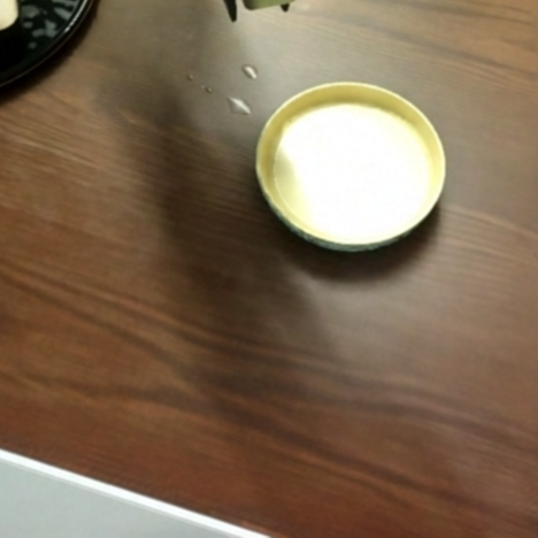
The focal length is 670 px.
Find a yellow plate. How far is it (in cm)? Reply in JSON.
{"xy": [373, 159], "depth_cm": 67.9}
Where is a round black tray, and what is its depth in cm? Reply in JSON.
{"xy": [50, 10], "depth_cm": 75.2}
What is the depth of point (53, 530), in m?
0.208
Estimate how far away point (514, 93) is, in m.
0.736
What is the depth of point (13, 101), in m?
0.709
